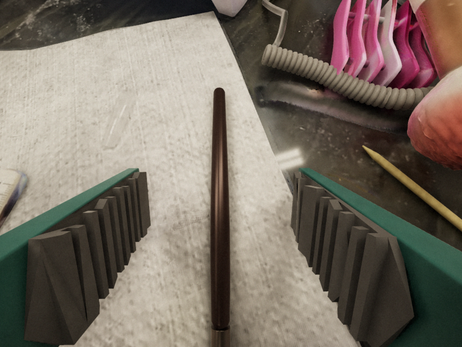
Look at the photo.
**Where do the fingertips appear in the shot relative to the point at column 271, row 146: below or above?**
In the shot, the fingertips are below the point at column 271, row 146.

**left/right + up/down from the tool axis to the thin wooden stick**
Right 4 inches, down 0 inches.

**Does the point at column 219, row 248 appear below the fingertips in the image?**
Yes.

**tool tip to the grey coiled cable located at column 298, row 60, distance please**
Approximately 3 inches.

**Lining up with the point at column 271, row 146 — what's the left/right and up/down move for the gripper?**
Right 1 inch, up 1 inch.

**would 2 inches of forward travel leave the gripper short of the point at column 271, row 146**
No.

